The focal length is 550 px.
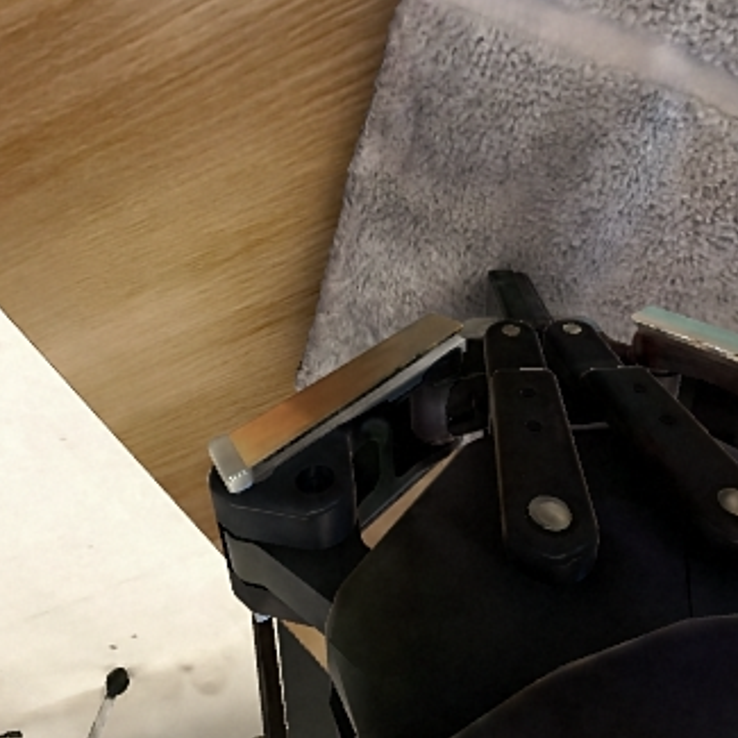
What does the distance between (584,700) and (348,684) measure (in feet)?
0.113

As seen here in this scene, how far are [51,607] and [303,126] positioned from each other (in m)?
1.662

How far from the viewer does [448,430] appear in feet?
0.404

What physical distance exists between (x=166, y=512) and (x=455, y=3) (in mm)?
1330

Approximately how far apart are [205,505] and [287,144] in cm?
16.2

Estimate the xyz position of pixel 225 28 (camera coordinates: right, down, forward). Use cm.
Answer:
(-4.0, -9.9, 14.9)

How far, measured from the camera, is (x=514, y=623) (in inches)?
2.71

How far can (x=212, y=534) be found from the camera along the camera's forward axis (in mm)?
269

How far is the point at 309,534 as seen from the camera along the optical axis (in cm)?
8.6

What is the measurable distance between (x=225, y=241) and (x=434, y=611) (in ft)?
0.485

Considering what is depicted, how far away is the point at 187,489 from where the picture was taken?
25.4cm

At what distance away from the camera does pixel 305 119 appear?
0.530 ft

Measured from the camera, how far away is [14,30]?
15.4 cm

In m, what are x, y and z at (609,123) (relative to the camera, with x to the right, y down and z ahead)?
(0.064, -0.066, 0.132)

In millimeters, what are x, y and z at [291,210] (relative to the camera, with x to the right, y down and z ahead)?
(-24, -55, 179)

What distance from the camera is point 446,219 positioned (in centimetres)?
15.6

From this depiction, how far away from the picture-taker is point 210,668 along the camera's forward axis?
64.43 inches
